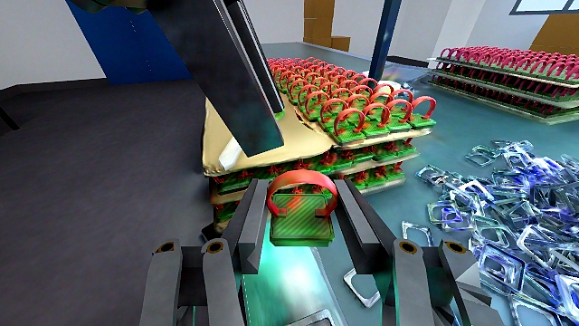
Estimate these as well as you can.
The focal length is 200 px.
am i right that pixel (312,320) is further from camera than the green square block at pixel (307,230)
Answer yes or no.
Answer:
yes
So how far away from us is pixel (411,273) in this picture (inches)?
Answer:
2.5 in
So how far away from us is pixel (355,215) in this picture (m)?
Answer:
0.103 m
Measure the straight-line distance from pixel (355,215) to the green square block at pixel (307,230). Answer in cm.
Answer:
4.4 cm
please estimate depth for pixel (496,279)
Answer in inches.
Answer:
9.5 in
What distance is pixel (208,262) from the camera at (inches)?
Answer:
2.7 in
